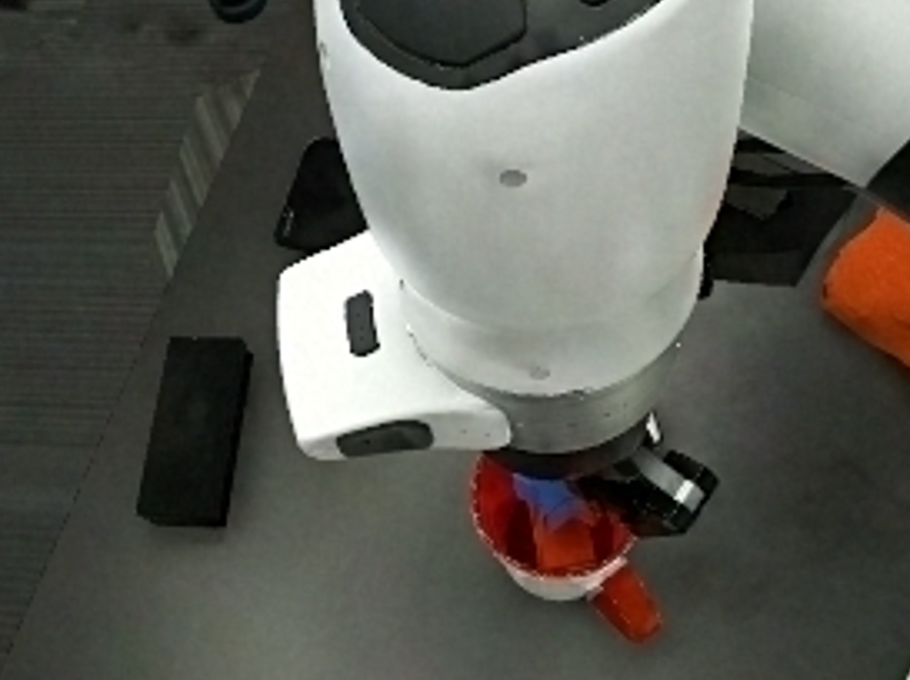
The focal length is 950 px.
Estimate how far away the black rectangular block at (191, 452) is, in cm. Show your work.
Real size ≈ 13.0 cm
Edges: (180, 525), (210, 336)
Apparent size = √((210 - 180)² + (525 - 336)²) = 191 px
Distance from the camera = focal length × real size / apparent size = 950 × 13.0 / 191 = 64.7 cm
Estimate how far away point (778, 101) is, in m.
0.22
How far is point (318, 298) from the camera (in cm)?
30.2
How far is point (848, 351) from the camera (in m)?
0.62
